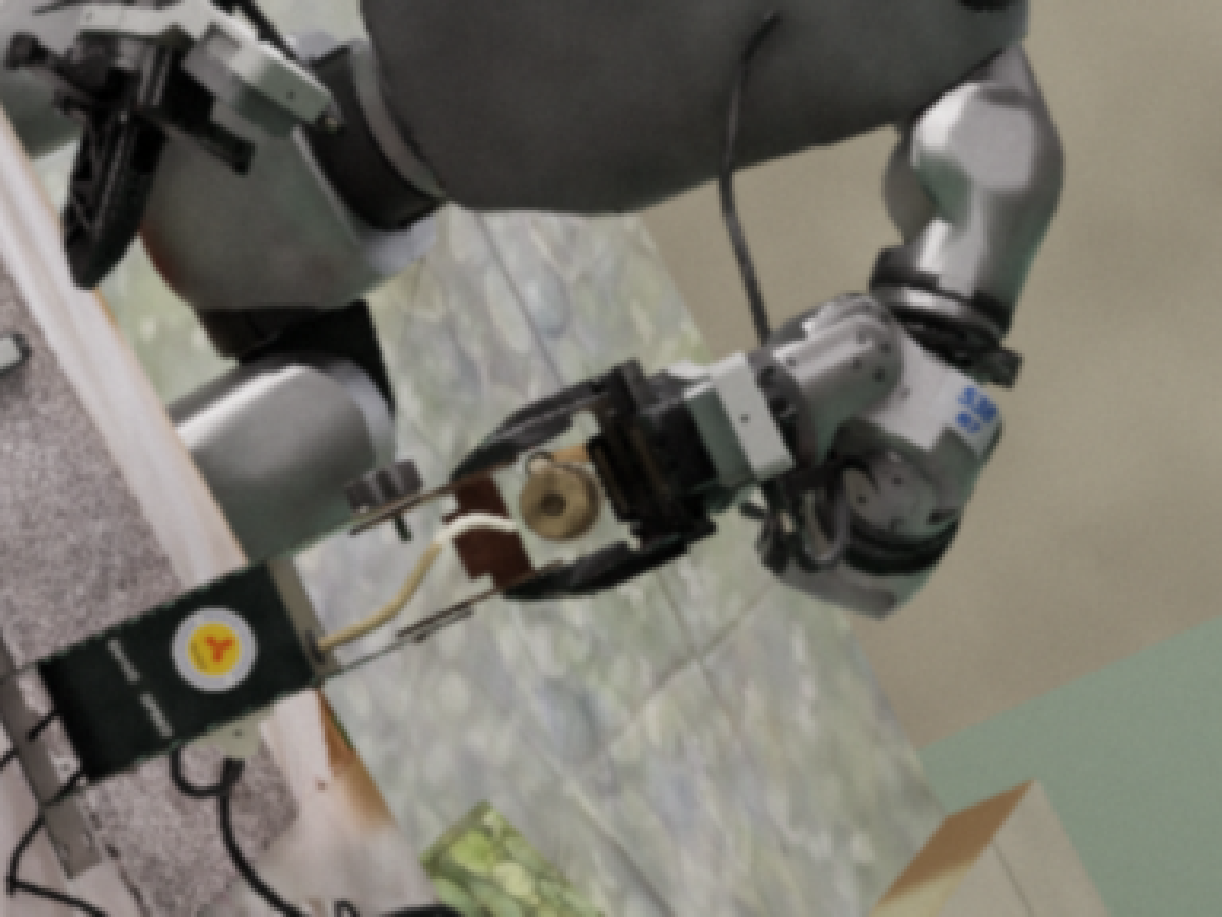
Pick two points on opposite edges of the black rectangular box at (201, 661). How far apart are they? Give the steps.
True size ≈ 22.3 cm
Edge pixels: (13, 746), (512, 522)
Apparent size = √((512 - 13)² + (746 - 522)²) = 547 px
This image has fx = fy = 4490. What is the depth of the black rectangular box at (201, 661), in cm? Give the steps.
Distance from the camera = focal length × true size / apparent size = 4490 × 22.3 / 547 = 183.0 cm
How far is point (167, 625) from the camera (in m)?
1.745
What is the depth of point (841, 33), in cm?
202.1
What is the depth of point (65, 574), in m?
1.944
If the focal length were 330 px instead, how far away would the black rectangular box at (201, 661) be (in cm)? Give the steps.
Distance from the camera = focal length × true size / apparent size = 330 × 22.3 / 547 = 13.5 cm
